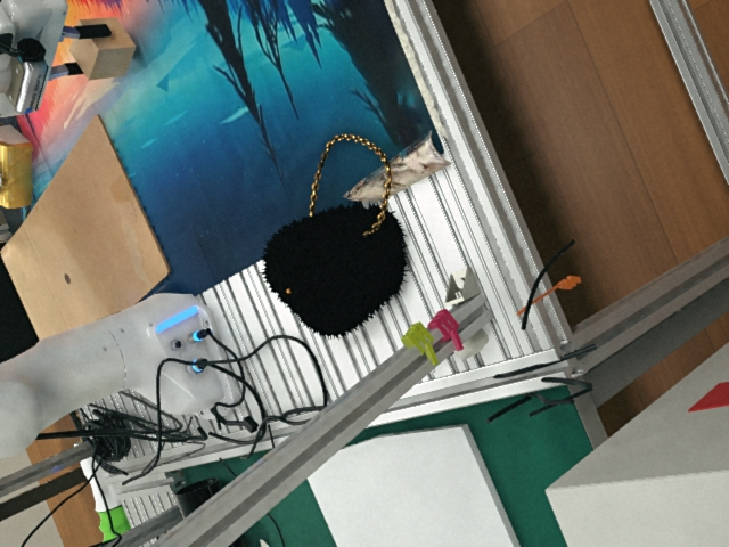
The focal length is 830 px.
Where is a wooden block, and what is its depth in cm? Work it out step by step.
Location: (100, 60)
Edges: (69, 51), (135, 45)
Apparent span = sqrt((135 - 69)^2 + (51 - 45)^2) = 66 px
Physical span ≈ 9.7 cm
Depth = focal length * physical span / apparent span = 830 * 9.7 / 66 = 122.0 cm
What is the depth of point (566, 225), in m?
1.718
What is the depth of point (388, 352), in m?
1.008
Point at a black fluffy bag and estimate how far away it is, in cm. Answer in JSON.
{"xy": [355, 275], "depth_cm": 92.2}
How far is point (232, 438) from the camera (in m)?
1.317
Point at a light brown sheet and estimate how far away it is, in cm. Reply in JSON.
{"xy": [91, 237], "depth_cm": 145.0}
